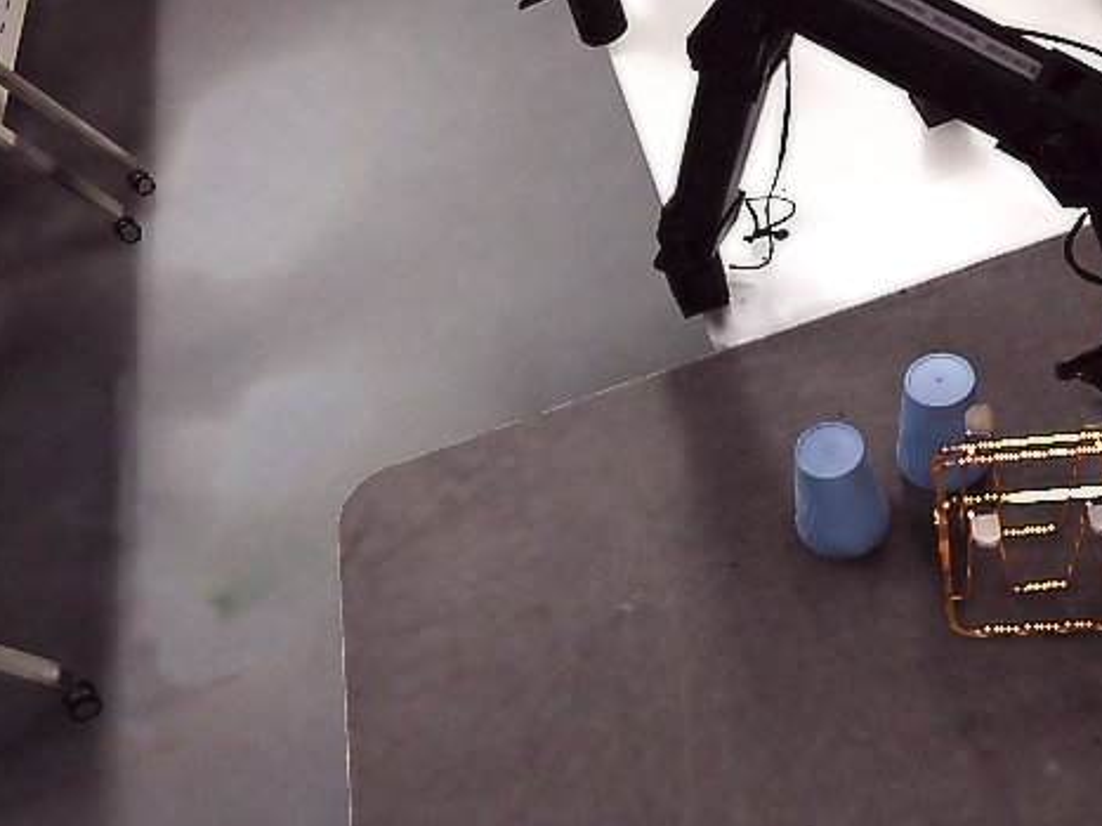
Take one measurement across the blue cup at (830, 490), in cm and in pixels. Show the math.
Real size ~ 7.4 cm
Edges: (795, 490), (881, 490)
Apparent size = 881 - 795 = 86 px
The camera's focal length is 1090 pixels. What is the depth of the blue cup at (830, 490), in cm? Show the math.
Depth = focal length * real size / apparent size = 1090 * 7.4 / 86 = 93.8 cm
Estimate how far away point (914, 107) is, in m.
1.229
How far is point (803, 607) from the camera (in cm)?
94.0
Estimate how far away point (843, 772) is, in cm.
85.3
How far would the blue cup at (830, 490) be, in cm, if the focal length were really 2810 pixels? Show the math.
Depth = focal length * real size / apparent size = 2810 * 7.4 / 86 = 241.8 cm
